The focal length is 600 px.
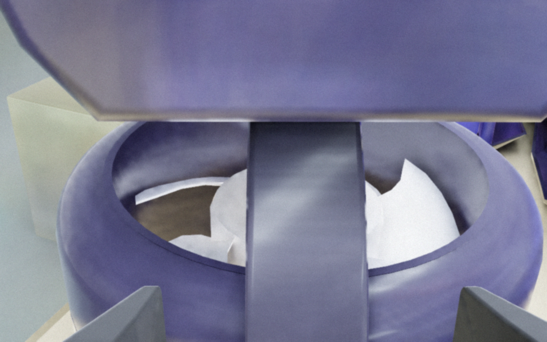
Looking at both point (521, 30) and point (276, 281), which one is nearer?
point (521, 30)

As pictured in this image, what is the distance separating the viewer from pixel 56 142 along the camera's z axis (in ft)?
4.458

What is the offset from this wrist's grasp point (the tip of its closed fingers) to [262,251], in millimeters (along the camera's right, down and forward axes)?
(-8, -6, 35)

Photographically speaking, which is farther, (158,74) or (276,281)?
(276,281)

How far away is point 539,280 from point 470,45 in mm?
213

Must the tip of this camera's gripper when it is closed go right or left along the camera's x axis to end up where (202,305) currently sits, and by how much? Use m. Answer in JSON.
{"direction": "left", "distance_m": 0.023}

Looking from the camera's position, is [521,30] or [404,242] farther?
[404,242]

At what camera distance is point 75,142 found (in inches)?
52.49

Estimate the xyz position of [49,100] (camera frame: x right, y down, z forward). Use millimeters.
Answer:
(-498, -156, 1340)

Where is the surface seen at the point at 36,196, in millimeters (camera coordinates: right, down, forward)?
(-581, 64, 1476)

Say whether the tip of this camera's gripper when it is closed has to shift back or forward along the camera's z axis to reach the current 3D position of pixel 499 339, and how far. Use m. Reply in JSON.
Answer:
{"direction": "back", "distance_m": 0.020}

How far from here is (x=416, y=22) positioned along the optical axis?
0.284ft

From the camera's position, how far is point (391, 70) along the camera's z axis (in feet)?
0.296

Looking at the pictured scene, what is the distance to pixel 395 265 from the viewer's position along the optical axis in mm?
151

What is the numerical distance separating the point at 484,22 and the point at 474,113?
1.5cm

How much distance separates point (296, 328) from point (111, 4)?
80 mm

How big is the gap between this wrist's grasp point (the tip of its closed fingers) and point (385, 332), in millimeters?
47

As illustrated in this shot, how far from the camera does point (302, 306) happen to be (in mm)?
133

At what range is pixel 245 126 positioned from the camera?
26.0 centimetres

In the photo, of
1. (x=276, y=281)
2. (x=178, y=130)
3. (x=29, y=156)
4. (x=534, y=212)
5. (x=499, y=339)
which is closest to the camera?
(x=499, y=339)

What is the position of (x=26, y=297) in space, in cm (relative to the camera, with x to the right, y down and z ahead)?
(-55.2, 28.4, 134.7)

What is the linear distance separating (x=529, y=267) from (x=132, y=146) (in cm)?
13.7

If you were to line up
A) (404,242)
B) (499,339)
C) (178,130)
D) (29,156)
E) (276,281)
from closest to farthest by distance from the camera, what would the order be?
(499,339) < (276,281) < (404,242) < (178,130) < (29,156)

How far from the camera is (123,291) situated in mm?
151

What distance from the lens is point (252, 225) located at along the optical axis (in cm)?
13.5
